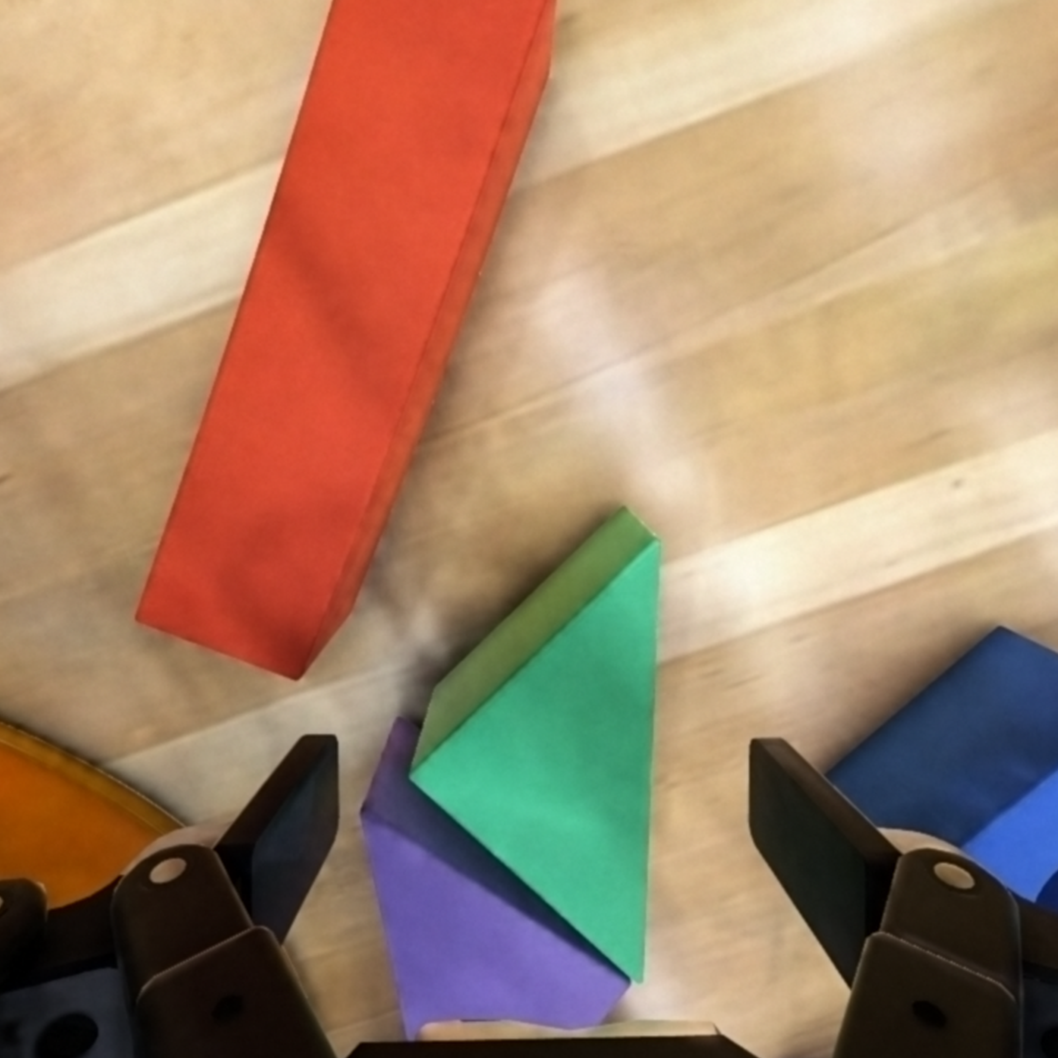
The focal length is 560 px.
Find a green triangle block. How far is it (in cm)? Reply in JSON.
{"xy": [541, 762], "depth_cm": 11.9}
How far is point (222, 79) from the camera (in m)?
0.14
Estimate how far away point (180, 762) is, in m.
0.16
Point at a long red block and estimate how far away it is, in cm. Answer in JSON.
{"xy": [320, 330], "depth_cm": 10.8}
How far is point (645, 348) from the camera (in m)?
0.14
